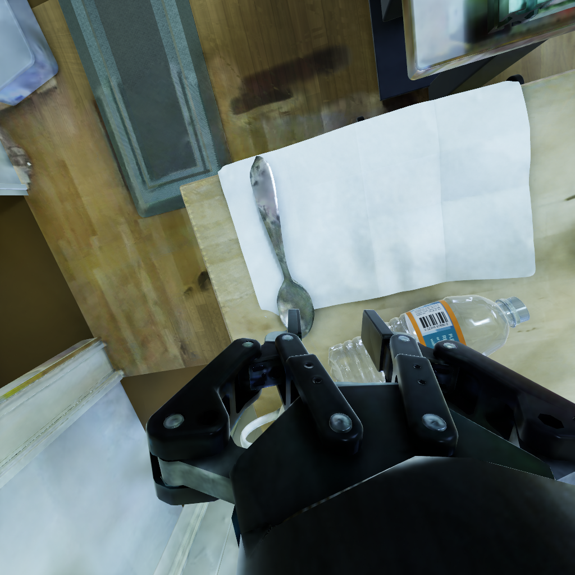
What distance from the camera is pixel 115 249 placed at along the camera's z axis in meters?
1.336

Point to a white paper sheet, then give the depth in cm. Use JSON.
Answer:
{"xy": [459, 192], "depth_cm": 25.6}

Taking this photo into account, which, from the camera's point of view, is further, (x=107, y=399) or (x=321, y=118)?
(x=107, y=399)

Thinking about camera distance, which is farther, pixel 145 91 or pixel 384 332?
pixel 145 91

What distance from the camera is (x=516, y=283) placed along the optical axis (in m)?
0.284

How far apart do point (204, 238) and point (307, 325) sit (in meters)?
0.155

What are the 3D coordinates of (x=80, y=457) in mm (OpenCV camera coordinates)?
(-992, 814, 1297)

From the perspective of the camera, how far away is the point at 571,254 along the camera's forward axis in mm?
269

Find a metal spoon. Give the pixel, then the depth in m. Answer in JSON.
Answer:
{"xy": [271, 219], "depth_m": 0.279}

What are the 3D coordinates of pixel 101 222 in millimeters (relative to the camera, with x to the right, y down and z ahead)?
(-892, -312, 1301)

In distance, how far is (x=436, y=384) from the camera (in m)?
0.089

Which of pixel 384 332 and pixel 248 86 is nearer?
pixel 384 332

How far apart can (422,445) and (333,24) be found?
52.34 inches

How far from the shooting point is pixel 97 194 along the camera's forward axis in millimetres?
1261

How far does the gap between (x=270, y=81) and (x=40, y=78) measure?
0.947 meters

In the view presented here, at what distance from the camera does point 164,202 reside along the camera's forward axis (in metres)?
1.230

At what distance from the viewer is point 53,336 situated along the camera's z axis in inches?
61.06

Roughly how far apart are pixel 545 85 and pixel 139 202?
1372mm

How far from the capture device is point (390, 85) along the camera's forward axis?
0.874m
